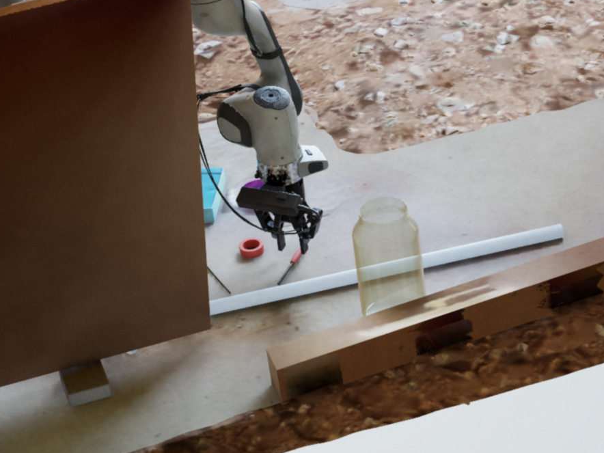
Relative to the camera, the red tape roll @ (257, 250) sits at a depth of 4.3 metres.
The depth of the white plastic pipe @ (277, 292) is 4.2 metres.
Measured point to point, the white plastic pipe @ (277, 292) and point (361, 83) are 0.8 metres apart.
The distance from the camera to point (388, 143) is 4.6 metres.
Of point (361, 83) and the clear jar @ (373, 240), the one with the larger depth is point (361, 83).
